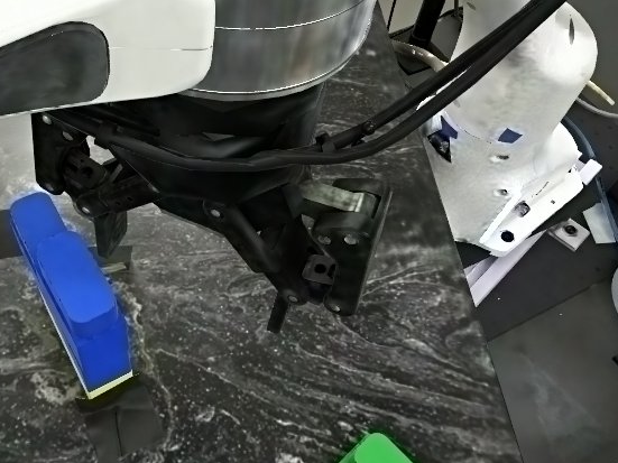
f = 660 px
> Which one's nearer, point (125, 131) or point (599, 108)?
point (125, 131)
> Along the viewing direction, how far away is point (187, 190)? A rough figure will do.
about 8 in
> distance camera point (431, 1)
A rough figure will do.
about 36 in
> What's the distance between point (431, 1) and point (187, 190)? A rough figure will do.
about 31 in
